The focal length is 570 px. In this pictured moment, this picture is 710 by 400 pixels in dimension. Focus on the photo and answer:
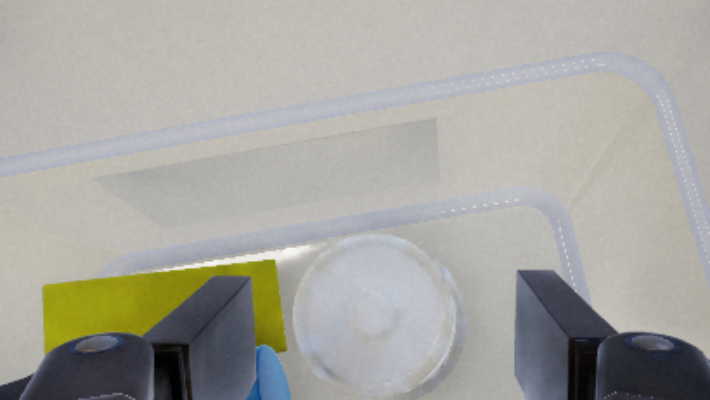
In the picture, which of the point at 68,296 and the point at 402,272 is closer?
the point at 402,272

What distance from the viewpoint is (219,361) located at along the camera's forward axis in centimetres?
9.1

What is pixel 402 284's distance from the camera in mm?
132

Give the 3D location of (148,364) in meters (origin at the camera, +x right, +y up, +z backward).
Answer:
(-0.023, -0.018, -0.066)

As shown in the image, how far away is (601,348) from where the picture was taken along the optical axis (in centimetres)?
6.5

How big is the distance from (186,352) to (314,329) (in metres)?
0.057

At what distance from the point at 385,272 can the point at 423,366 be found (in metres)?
0.023

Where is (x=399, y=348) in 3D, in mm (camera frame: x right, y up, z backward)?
(10, -34, -128)

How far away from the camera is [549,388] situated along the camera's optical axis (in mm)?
83

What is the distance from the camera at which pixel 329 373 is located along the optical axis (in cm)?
12.9

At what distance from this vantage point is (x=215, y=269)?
178 millimetres

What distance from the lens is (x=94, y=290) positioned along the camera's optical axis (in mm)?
167

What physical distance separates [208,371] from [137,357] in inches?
0.85

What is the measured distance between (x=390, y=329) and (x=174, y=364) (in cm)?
6.3

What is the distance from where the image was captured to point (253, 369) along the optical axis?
11.2cm

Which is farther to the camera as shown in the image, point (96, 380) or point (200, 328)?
point (200, 328)

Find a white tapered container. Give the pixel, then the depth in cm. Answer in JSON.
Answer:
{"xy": [399, 341], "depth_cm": 12.9}
